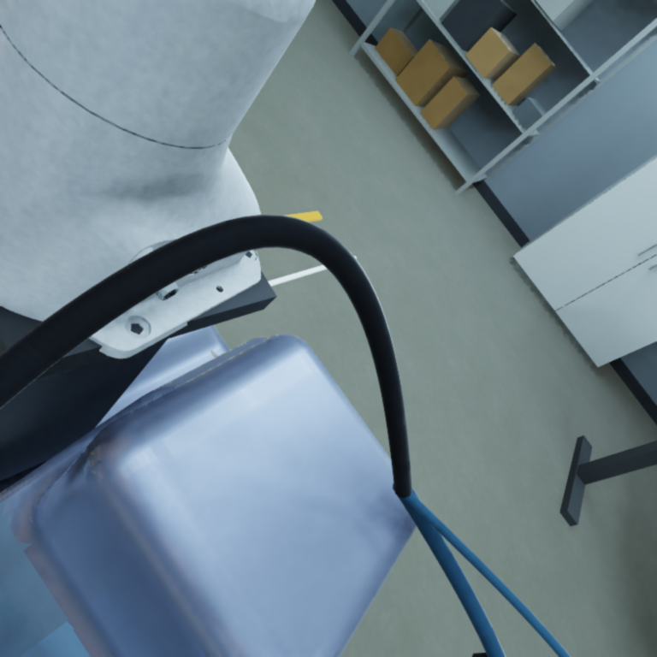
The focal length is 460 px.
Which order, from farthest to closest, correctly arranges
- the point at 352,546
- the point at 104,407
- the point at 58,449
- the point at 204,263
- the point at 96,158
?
the point at 58,449 → the point at 104,407 → the point at 352,546 → the point at 96,158 → the point at 204,263

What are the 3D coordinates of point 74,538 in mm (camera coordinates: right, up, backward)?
(-166, -138, -302)

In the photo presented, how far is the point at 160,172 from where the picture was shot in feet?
0.706

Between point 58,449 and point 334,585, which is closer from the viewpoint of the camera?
point 334,585

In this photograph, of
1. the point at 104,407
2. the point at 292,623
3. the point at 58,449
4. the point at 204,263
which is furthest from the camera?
the point at 58,449

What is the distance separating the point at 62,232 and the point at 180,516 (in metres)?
0.161

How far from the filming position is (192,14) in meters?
0.159

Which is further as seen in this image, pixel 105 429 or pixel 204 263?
pixel 105 429

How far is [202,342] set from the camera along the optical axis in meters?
0.764

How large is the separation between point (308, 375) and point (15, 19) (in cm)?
26.5

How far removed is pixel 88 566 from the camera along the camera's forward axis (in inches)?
12.05

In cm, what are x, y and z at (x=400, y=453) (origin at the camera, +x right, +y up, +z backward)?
(4.6, -7.9, -29.0)

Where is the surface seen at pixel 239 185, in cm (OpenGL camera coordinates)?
(-5.9, 9.5, -30.5)

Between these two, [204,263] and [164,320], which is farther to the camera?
[164,320]

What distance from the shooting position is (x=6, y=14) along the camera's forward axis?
172mm

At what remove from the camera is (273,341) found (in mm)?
371

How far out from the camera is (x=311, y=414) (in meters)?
0.346

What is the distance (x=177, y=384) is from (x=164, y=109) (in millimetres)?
242

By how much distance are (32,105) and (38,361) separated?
114 mm

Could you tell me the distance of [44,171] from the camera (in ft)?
0.673

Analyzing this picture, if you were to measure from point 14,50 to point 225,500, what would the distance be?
236mm

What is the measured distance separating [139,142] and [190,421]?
0.161 m

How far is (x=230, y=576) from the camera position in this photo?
253mm
